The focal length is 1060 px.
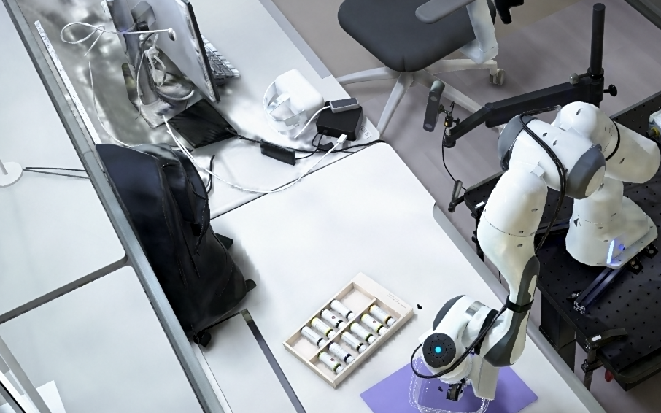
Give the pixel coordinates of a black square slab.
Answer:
(190, 126)

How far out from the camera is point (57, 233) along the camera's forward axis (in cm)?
302.7

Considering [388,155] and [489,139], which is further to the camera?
[489,139]

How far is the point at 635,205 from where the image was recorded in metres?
2.599

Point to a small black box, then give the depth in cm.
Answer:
[285,154], 305.5 cm

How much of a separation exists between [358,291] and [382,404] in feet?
1.124

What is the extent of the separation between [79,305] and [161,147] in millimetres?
539

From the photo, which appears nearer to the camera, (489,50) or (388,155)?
(388,155)

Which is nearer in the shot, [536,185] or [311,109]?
[536,185]

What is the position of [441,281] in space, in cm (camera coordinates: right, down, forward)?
(28.4, 19.1, 272.0)

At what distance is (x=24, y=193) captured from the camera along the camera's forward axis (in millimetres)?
3159

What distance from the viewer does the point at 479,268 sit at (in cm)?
273.3

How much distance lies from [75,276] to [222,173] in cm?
51.6

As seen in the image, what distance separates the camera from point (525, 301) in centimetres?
211.9

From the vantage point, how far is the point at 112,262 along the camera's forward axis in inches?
115.14

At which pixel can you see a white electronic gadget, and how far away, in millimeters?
[296, 98], 3144 millimeters

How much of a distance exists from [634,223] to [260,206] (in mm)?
1020

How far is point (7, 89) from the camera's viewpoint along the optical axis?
3498 mm

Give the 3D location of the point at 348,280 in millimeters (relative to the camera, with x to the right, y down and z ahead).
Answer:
(46, 192, 2764)

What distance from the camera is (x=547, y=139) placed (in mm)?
2058
